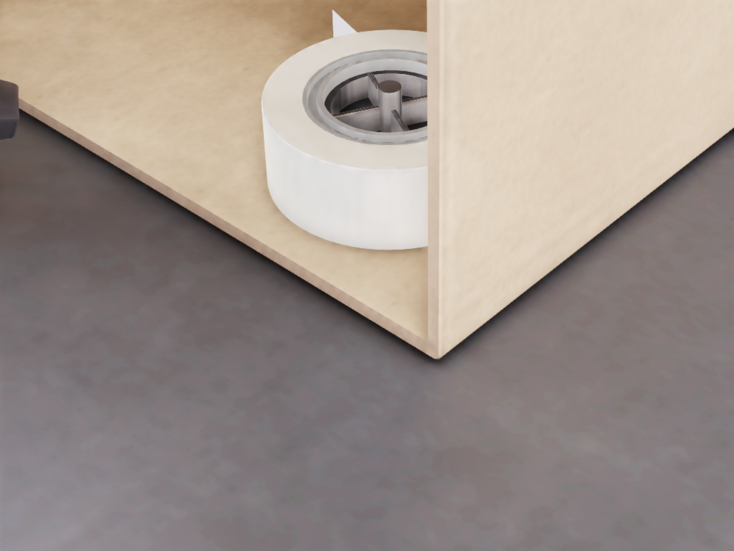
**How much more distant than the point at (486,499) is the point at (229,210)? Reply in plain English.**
Just about 5.4 cm.

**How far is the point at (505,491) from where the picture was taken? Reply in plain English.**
Depth: 25.3 cm.

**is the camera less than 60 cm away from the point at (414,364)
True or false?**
true

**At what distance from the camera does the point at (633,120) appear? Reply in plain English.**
29.1 cm or so.

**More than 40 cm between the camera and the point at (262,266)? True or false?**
false

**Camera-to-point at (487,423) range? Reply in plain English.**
Depth: 26.5 cm.

